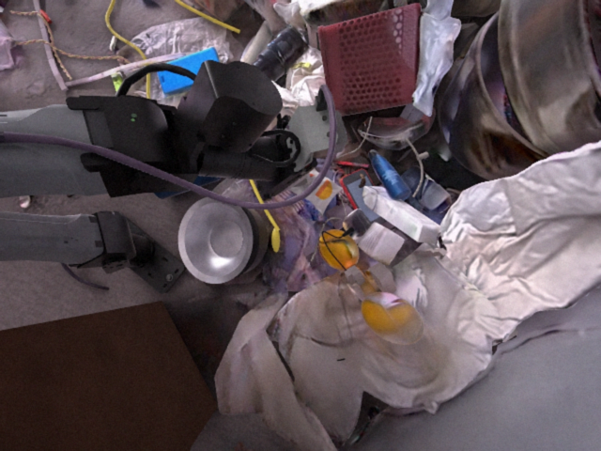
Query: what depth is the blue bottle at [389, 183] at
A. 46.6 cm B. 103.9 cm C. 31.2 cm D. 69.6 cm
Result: A
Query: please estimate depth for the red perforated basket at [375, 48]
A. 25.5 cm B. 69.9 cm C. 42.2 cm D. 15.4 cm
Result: C
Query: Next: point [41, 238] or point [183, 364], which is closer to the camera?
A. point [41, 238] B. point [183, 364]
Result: A
